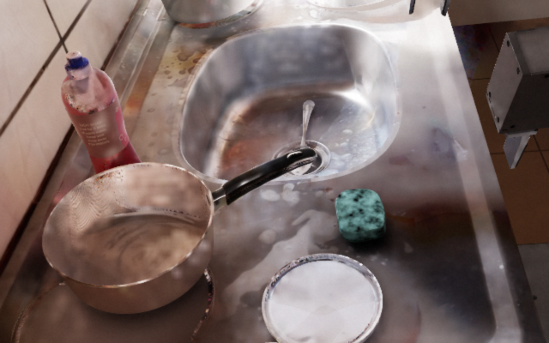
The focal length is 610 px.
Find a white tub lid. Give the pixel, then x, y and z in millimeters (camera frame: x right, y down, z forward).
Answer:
[297, 290], at (24, 127, 648)

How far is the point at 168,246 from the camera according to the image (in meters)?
0.73

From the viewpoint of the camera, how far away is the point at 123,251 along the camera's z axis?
729mm

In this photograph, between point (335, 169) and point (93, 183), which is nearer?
point (93, 183)

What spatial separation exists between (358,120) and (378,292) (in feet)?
1.70

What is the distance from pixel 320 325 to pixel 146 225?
265mm

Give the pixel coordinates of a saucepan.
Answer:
(134, 266)

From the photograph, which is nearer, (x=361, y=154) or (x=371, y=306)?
(x=371, y=306)

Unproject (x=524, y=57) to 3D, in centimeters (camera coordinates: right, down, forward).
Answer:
(19.0, -8.7, 46.2)

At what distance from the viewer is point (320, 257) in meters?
0.68

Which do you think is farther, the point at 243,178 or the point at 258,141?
the point at 258,141

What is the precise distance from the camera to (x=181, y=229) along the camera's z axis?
0.74 m

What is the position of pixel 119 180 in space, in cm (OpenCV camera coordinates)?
(-19.0, 1.1, 74.7)

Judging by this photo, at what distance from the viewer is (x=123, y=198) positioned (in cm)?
76.1

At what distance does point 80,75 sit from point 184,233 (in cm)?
22.0

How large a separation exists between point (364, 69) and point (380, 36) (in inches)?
3.35

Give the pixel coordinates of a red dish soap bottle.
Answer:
(93,101)

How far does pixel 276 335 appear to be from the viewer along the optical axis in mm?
605

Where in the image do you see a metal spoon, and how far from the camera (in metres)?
(306, 114), 1.122 metres

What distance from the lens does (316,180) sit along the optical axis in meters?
0.79

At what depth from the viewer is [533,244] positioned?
4.444 feet

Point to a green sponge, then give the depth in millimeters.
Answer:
(356, 219), 694 millimeters
